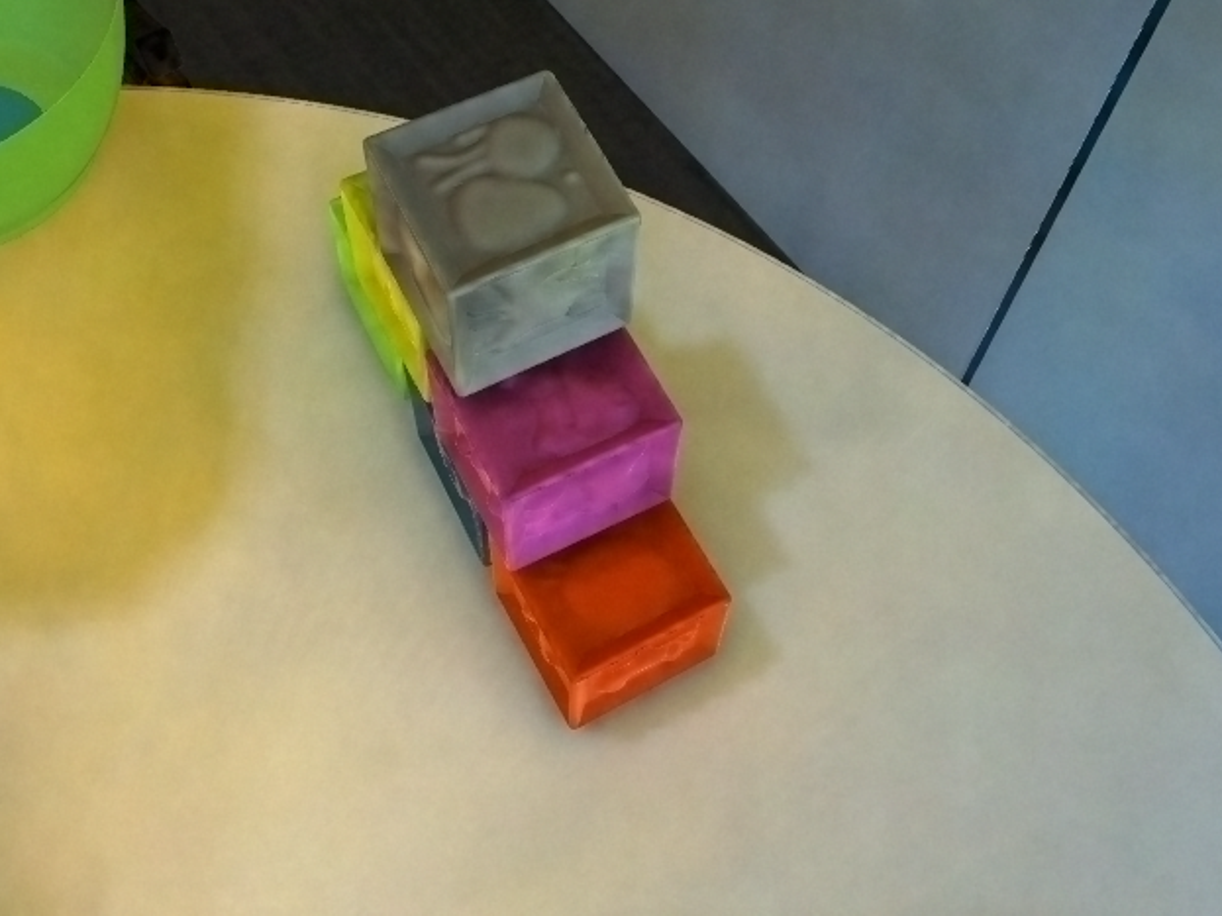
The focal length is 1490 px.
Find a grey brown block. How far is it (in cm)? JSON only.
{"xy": [509, 222], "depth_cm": 37.4}
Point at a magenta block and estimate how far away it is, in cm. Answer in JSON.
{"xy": [607, 461], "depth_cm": 41.1}
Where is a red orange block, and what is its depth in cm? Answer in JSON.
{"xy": [622, 628], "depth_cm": 43.7}
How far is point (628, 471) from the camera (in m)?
0.425
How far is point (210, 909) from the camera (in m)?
0.438
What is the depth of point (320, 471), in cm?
50.9
